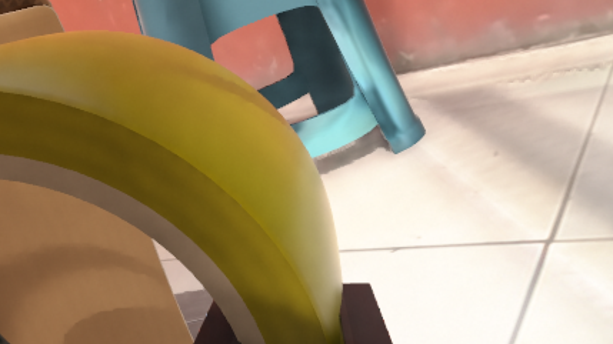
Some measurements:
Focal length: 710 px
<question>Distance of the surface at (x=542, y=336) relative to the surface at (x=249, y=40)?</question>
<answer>Around 38.4 inches.</answer>
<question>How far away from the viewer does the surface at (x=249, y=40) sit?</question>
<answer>Its depth is about 51.6 inches.</answer>
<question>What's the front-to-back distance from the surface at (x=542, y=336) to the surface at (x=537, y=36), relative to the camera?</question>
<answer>by 25.2 inches</answer>
